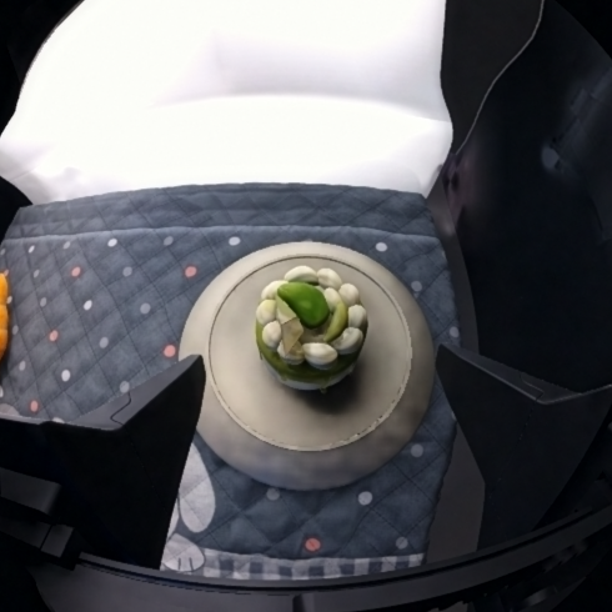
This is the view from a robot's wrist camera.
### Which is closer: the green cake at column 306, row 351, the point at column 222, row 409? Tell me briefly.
The green cake at column 306, row 351, I think.

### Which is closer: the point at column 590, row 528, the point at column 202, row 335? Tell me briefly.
The point at column 590, row 528, I think.

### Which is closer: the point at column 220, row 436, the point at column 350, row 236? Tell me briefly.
The point at column 220, row 436, I think.

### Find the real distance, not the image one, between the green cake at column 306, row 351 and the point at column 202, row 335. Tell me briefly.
It's about 3.6in.

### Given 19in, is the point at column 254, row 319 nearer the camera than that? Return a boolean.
true

